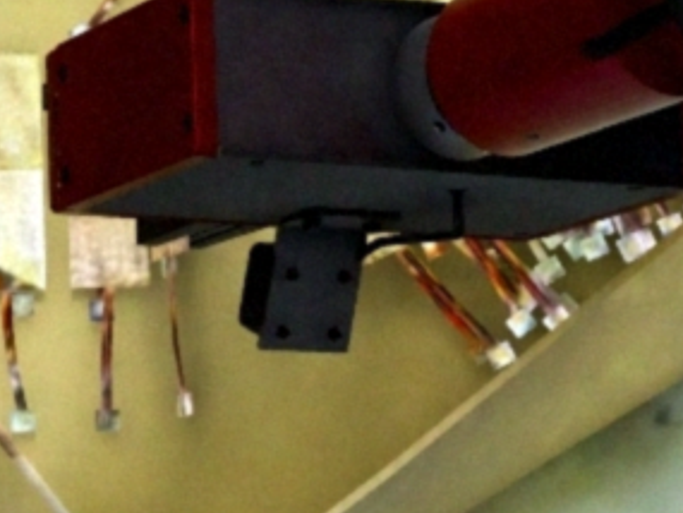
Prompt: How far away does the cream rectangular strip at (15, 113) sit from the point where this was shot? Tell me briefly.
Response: 103.4 cm.

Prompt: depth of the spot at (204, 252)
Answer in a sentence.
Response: The depth is 103.7 cm.

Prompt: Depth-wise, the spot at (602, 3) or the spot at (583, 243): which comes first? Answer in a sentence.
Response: That's the spot at (602, 3).

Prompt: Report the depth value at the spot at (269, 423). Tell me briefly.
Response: Close to 103.1 cm.

